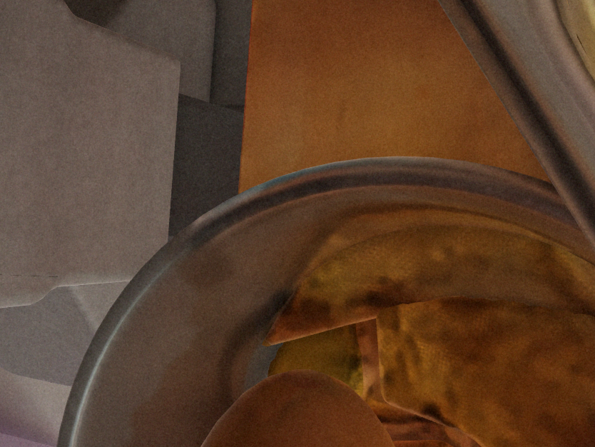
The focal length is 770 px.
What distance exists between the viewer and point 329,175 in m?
0.185

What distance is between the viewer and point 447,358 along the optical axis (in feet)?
0.790

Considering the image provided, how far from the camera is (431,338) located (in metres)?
0.243

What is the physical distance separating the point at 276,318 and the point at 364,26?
11.3cm

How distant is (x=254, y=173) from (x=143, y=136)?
24.2cm

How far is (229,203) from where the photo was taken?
197 mm

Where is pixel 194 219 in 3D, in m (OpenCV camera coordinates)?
(-0.084, -0.003, 0.626)

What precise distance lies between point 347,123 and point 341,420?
19.7cm

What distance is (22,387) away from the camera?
1338mm

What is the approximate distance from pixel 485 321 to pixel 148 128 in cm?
35.1

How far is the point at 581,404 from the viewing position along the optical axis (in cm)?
22.1

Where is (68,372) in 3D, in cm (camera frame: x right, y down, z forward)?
(-25.5, 16.6, 85.1)

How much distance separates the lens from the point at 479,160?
26.9 cm

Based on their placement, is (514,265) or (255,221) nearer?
(255,221)

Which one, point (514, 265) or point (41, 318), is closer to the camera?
point (514, 265)

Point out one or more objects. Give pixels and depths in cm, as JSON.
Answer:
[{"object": "yellow tofu slice", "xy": [569, 405], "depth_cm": 22.3}]

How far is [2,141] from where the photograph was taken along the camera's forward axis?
0.414 metres

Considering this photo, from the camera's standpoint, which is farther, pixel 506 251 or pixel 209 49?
pixel 209 49
